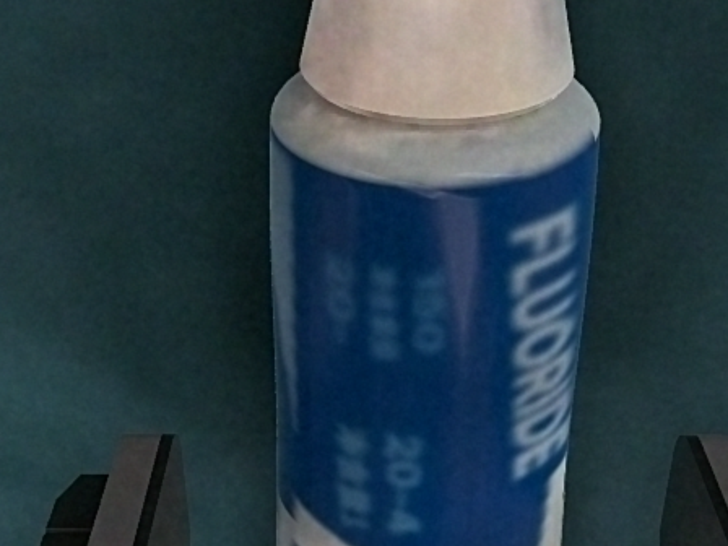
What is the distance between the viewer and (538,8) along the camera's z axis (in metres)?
0.116

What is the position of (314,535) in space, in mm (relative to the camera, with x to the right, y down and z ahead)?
(-6, 33, 147)

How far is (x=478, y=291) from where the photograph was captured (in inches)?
4.80

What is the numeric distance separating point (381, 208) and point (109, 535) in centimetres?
4.8

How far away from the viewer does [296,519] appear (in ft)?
0.490

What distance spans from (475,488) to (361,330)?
1.02 inches

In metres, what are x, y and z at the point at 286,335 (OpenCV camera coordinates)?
(-0.009, 0.007, 0.136)

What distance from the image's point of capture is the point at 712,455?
0.468 ft

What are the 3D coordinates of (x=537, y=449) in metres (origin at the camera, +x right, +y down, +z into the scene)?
(0.021, 0.021, 0.139)

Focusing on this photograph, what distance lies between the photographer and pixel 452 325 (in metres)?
0.124

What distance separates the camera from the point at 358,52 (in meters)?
0.116

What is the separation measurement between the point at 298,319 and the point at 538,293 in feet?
0.088

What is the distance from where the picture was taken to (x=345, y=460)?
137 millimetres

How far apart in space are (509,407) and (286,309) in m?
0.027

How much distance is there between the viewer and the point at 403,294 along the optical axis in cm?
12.2

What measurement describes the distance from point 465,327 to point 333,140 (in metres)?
0.024

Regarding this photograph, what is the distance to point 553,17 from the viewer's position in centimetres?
11.8
